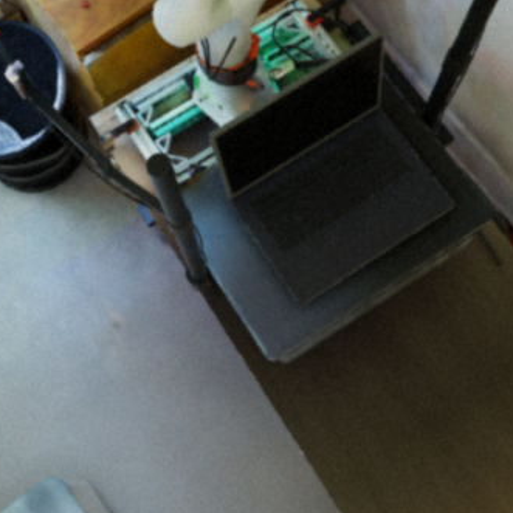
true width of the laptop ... 35 cm
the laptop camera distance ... 147 cm
